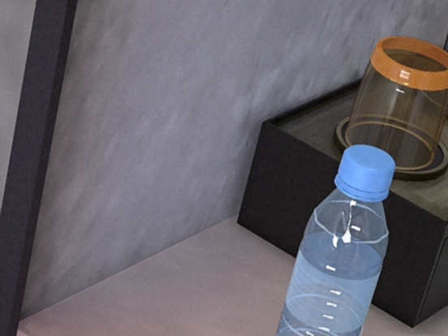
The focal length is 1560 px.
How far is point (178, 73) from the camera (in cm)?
108.1
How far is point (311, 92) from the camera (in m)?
1.260
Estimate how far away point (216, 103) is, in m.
1.143
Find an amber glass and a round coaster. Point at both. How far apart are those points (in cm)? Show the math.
Amber glass: at (406, 88), depth: about 115.0 cm
Round coaster: at (420, 175), depth: about 117.6 cm
Offset in the image plane: about 6.5 cm
Depth offset = 117.6 - 115.0 = 2.6 cm
Straight-line distance = sqrt(offset in the image plane^2 + depth offset^2) = sqrt(6.5^2 + 2.6^2) = 7.0 cm
